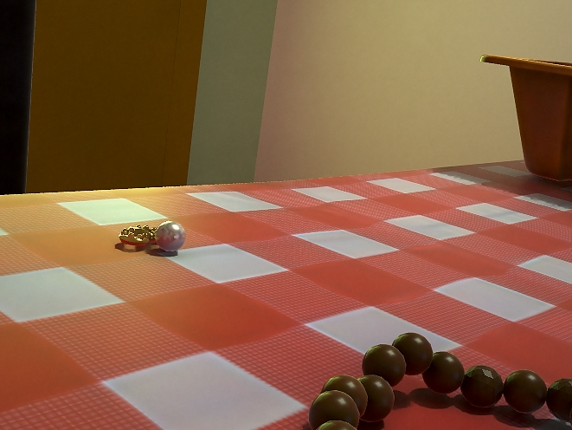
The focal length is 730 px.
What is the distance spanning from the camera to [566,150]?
386 mm

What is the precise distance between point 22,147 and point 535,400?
51.0 cm

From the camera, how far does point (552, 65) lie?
14.29 inches

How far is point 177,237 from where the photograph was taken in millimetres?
193

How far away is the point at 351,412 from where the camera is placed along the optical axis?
0.353 feet

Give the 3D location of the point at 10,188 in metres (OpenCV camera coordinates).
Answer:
(-0.213, -0.020, 0.567)

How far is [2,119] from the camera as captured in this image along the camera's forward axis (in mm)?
547

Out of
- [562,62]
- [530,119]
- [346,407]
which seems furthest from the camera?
[562,62]

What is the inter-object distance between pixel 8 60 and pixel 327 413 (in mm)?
501

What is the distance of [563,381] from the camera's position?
0.129 meters

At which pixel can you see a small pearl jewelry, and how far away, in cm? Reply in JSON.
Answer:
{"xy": [174, 236], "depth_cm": 19.3}

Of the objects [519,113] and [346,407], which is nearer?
[346,407]

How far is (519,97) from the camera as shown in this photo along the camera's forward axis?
39.4 centimetres

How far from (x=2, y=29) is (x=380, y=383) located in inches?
19.37

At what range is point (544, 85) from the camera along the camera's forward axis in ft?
1.250

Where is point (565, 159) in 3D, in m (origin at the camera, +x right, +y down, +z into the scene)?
(0.149, -0.030, 0.388)

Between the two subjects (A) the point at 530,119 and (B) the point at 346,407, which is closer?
(B) the point at 346,407
